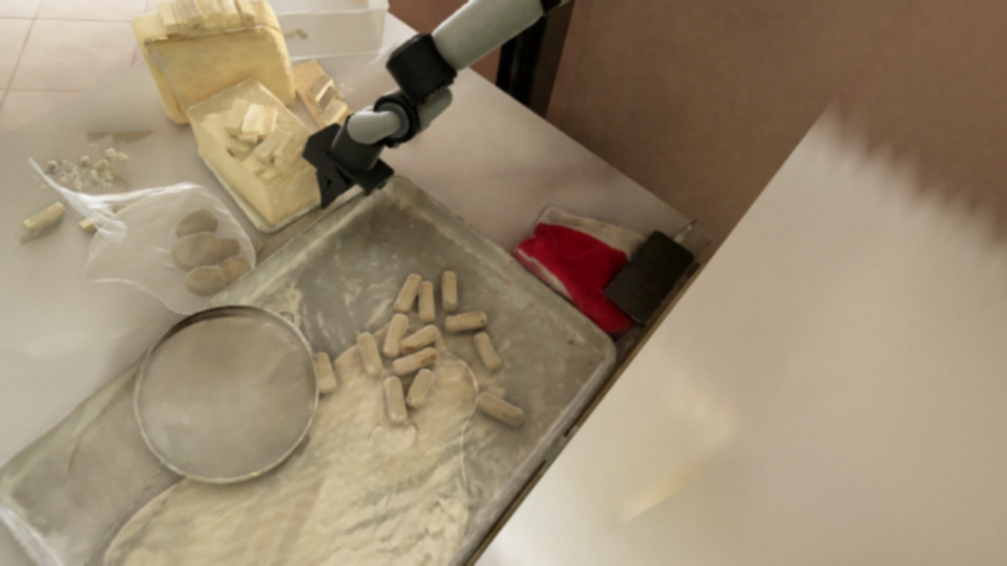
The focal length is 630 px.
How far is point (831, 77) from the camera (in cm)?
123.5
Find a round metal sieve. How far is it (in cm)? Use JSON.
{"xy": [237, 408], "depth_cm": 73.2}
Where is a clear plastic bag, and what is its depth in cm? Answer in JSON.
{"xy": [184, 246], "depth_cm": 75.6}
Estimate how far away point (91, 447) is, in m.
0.700
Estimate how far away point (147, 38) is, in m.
0.831
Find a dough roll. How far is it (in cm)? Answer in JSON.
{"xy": [376, 367], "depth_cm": 76.9}
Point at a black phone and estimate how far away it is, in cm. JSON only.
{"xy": [658, 256], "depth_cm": 91.4}
